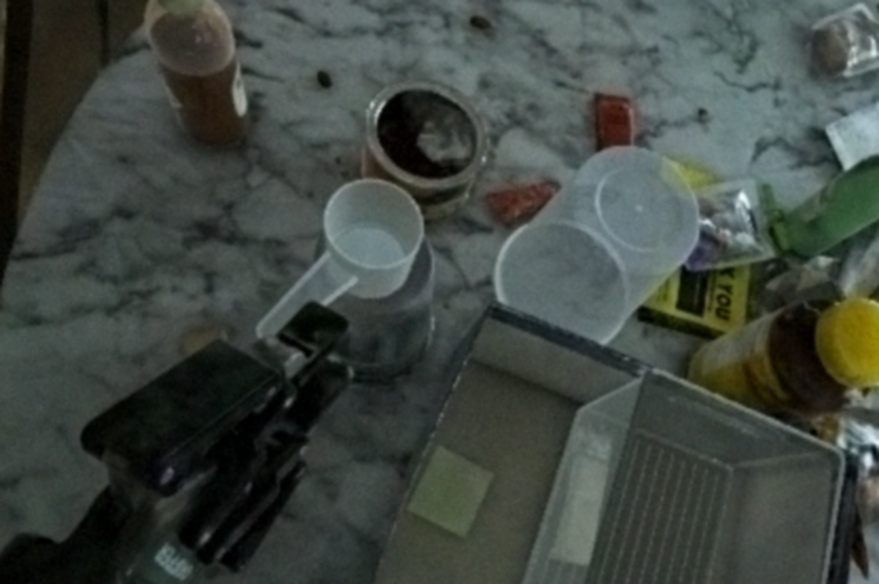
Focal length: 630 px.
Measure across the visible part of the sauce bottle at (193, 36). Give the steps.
Real size ≈ 4.7 cm
Edges: (152, 50), (230, 24)
Apparent size = √((230 − 152)² + (50 − 24)²) = 82 px
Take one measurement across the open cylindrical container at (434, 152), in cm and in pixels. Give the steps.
Real size ≈ 8.7 cm
Edges: (368, 102), (472, 181)
Apparent size = √((472 − 368)² + (181 − 102)²) = 131 px
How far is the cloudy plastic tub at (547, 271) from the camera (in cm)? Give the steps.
Real size ≈ 8.9 cm
Edges: (550, 200), (652, 293)
Apparent size = √((652 − 550)² + (293 − 200)²) = 138 px
Depth = focal length × real size ÷ apparent size = 630 × 8.9 ÷ 138 = 40.6 cm
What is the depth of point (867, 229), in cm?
60.0
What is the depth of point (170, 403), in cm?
20.3
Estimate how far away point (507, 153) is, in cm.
52.8
